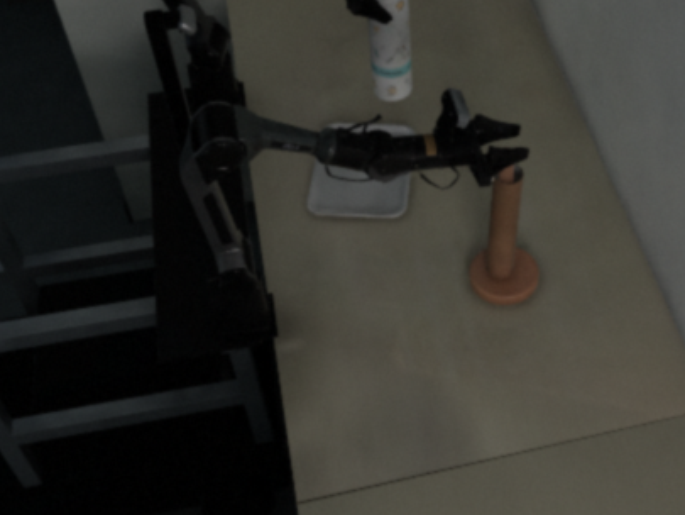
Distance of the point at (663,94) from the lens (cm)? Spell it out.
one hundred seventy centimetres

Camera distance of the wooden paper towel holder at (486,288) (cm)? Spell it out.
one hundred eighty-nine centimetres

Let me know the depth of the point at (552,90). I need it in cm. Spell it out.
two hundred twenty-six centimetres

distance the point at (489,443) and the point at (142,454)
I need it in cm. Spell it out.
ninety-one centimetres

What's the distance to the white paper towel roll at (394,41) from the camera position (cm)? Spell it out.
two hundred five centimetres

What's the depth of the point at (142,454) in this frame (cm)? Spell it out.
two hundred thirty-two centimetres

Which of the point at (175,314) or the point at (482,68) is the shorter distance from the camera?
the point at (175,314)

